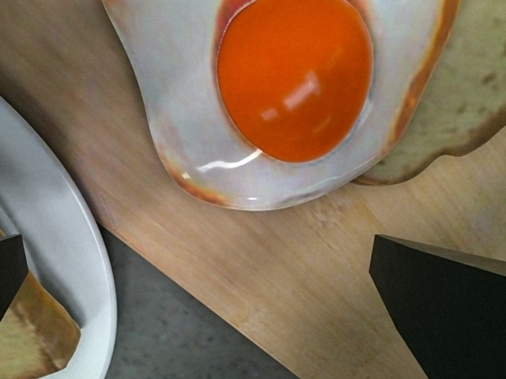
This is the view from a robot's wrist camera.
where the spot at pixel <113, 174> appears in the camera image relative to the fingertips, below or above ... above
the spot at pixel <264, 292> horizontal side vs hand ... right
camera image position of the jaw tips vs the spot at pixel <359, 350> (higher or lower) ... higher
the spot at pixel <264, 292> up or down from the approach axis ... down
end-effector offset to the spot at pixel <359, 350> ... 69 millimeters right, 69 millimeters down and 50 millimeters forward
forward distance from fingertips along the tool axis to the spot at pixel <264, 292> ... 45 millimeters
